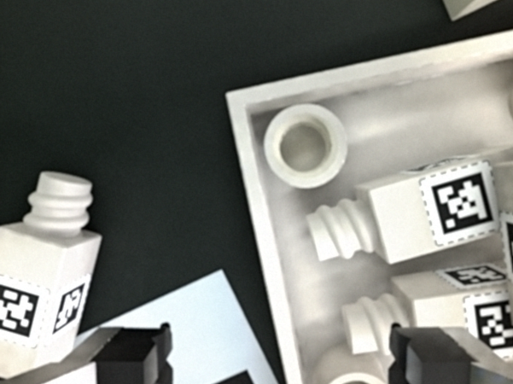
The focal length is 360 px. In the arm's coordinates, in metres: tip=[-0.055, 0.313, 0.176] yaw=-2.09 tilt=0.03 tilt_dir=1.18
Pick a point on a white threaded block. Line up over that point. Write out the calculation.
White threaded block: at (428, 212)
Going straight down, the gripper lands at: (282, 257)
Gap right in the picture ≈ 0.055 m
Gap up in the picture ≈ 0.025 m
Picture right, in the arm's axes = (cos(yaw), sin(yaw)) = (cos(-2.09), sin(-2.09)) = (-0.496, -0.868)
Picture up, in the arm's axes = (-sin(yaw), cos(yaw)) = (0.868, -0.496)
Move = gap right × picture right + gap up × picture up = 0.055 × (-0.496, -0.868) + 0.025 × (0.868, -0.496) = (-0.006, -0.060) m
New position = tip + move = (-0.055, 0.313) + (-0.006, -0.060) = (-0.061, 0.253) m
Length of the move = √((-0.006)² + (-0.060)²) = 0.060 m
Already lined up (within 0.02 m)? 0.060 ≥ 0.02, so no
